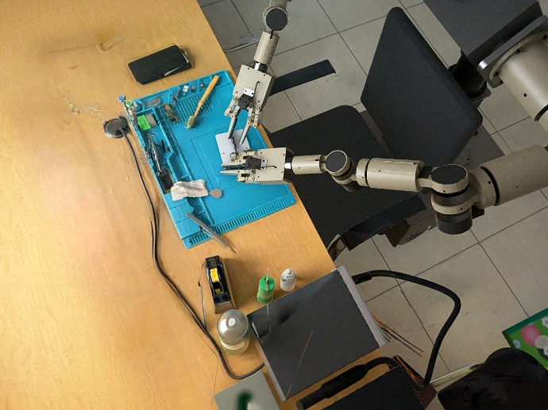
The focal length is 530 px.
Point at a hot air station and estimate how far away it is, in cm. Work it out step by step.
Location: (314, 319)
Opposite edges: (261, 359), (366, 305)
Span in pixels = sqrt((366 - 261)^2 + (359 - 305)^2) = 118 px
Actual span ≈ 24.9 cm
Distance from the camera = focal length * actual span / span in pixels = 530 * 24.9 / 118 = 111.8 cm
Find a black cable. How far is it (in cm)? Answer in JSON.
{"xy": [159, 268], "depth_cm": 126.6}
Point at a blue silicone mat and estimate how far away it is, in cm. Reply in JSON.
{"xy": [221, 216], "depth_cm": 134.6}
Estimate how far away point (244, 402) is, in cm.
112.7
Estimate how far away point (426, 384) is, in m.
1.312
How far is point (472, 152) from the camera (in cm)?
206.9
